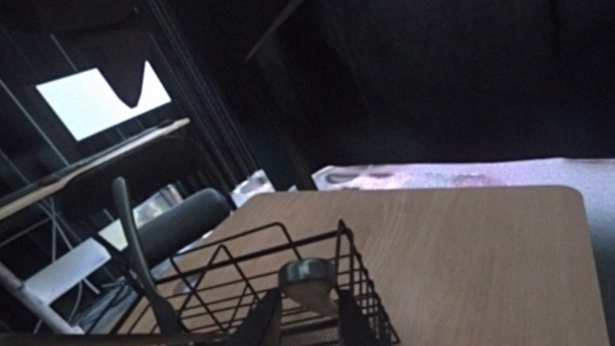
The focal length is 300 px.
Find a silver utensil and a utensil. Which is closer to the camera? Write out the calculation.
Silver utensil: at (160, 306), depth ≈ 26.4 cm
Utensil: at (314, 290), depth ≈ 9.2 cm
Comparison: 9.2 < 26.4
Closer to the camera: utensil
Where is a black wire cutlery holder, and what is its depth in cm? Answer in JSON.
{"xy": [382, 338], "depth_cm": 22.8}
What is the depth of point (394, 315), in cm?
30.2
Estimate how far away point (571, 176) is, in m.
1.245
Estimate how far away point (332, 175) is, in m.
2.097
